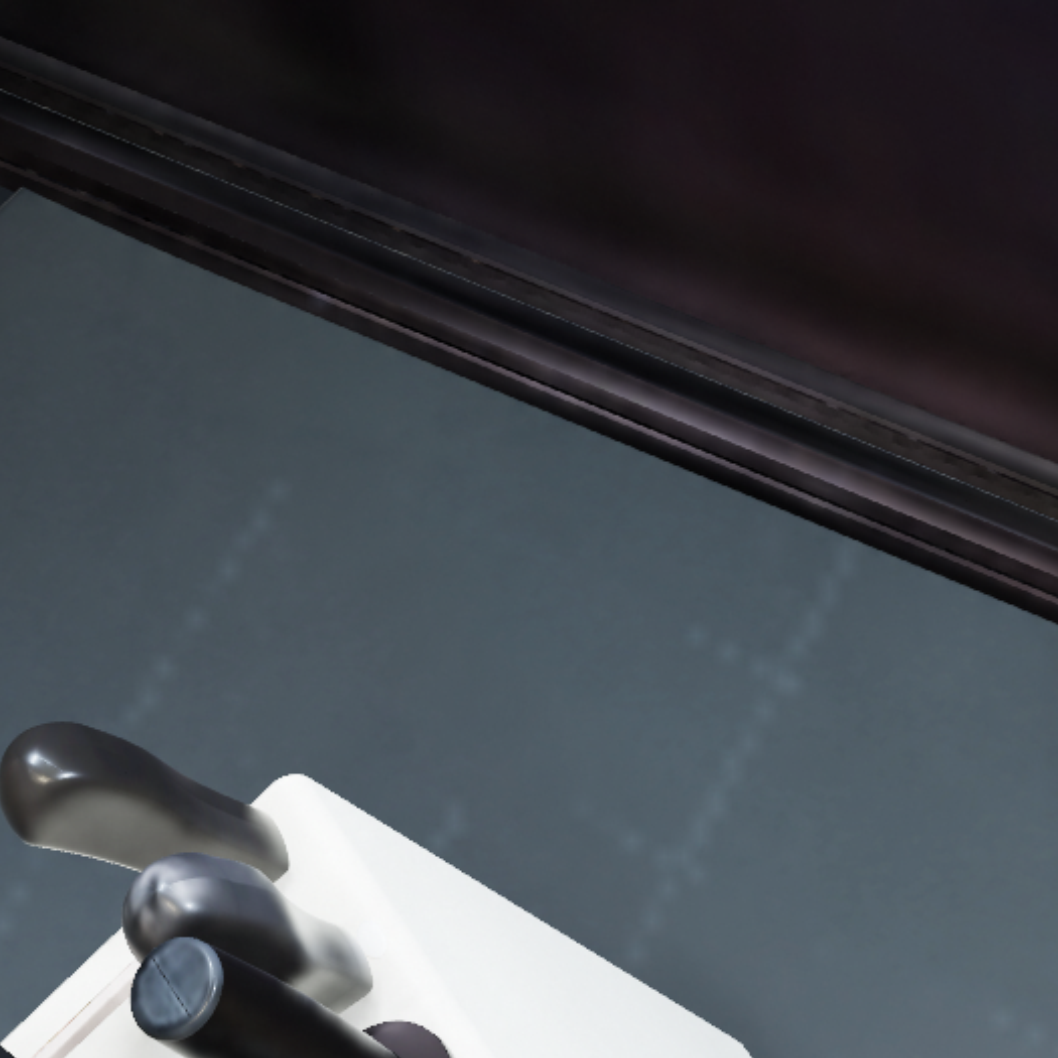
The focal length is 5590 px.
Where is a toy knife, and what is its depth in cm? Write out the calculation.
Pixel: (146, 809)
Opposite edges: (132, 868), (159, 757)
Apparent span = √((159 - 132)² + (868 - 757)²) = 114 px
Real span ≈ 1.6 cm
Depth = focal length × real span / apparent span = 5590 × 1.6 / 114 = 78.5 cm
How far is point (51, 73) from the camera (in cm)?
109.4
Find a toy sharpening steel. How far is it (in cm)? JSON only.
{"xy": [287, 1048], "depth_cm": 74.8}
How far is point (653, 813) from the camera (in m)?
0.988
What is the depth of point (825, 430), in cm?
102.2
